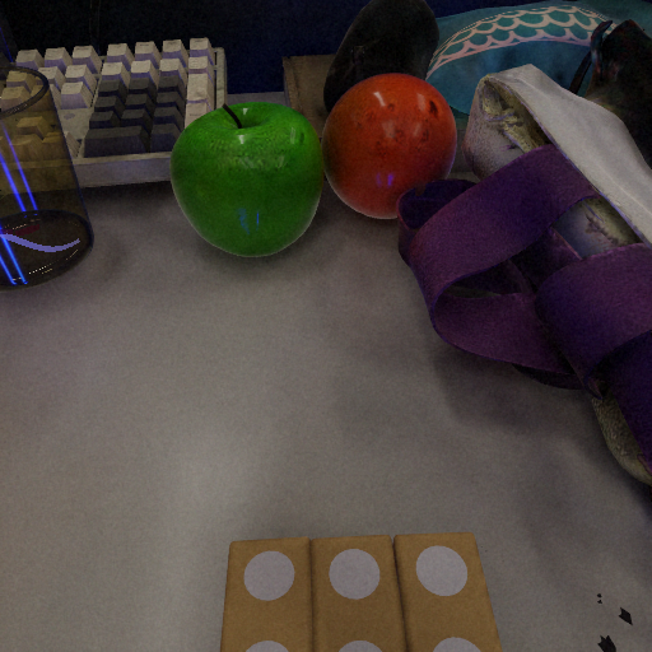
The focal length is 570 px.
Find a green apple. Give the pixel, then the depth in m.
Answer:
(275, 182), 0.274 m

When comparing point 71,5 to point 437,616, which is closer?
point 437,616

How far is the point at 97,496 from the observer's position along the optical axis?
0.678 ft

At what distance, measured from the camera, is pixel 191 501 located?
0.671ft

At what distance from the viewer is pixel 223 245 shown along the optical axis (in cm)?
29.9

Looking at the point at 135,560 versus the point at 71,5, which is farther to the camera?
the point at 71,5

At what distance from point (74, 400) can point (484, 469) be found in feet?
0.555

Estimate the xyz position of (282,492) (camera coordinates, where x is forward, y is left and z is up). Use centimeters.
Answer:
(20.6, 1.6, -6.0)

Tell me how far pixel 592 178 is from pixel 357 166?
119 mm

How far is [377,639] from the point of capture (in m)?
0.116

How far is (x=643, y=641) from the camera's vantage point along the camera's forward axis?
0.168 meters

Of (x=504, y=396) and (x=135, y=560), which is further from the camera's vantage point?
(x=504, y=396)

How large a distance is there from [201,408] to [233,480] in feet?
0.127

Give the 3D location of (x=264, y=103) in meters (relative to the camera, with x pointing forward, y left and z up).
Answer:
(0.298, 0.032, 0.116)

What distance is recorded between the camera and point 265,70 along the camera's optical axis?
485mm

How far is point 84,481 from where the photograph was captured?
0.211 meters

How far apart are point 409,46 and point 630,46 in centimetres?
12.6

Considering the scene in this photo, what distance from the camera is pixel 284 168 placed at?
27.4 cm
